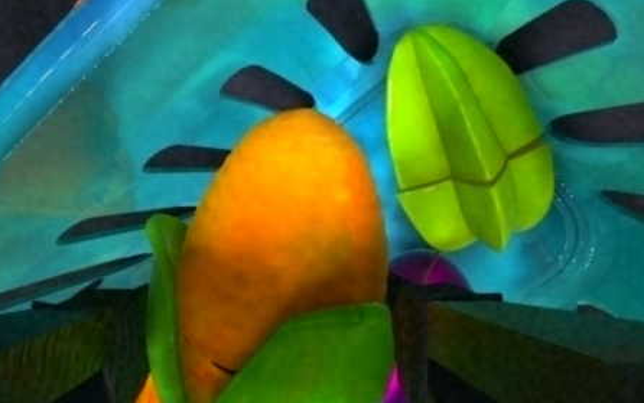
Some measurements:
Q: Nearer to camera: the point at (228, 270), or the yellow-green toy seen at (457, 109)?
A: the point at (228, 270)
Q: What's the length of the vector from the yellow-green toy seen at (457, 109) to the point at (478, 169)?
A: 0.7 in
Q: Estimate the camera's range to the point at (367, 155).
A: 8.7 in
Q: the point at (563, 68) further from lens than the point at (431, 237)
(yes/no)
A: no
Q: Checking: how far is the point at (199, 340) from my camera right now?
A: 3.7 in
